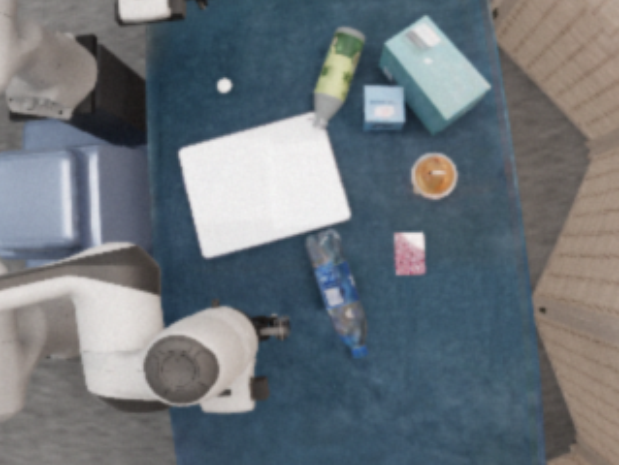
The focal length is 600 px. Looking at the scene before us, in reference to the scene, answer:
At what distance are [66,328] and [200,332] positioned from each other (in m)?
0.546

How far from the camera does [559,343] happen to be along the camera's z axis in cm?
162.0

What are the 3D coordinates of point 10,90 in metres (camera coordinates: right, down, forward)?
(-0.617, -0.264, 1.101)

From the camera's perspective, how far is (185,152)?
1161 mm

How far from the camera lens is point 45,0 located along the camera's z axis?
195.6cm

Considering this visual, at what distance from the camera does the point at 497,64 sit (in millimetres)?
1131

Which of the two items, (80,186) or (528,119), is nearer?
(80,186)

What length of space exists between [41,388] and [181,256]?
1.162 m

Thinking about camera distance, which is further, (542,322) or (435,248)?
(542,322)

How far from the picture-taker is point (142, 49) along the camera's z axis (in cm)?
193.0

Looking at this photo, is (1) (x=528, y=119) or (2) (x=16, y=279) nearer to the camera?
(2) (x=16, y=279)

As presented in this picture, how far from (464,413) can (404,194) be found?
0.454 meters

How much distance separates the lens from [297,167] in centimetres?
114.8

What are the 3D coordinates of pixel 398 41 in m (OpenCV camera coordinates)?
(0.153, -0.326, 0.981)

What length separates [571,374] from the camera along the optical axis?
161.9cm

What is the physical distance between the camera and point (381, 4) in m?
1.146

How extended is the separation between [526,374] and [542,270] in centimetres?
80.8

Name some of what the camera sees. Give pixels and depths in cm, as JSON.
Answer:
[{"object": "white board", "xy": [241, 183], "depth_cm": 115.4}, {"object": "green box", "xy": [437, 66], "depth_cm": 97.7}, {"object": "clear bottle", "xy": [332, 281], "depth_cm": 108.5}]
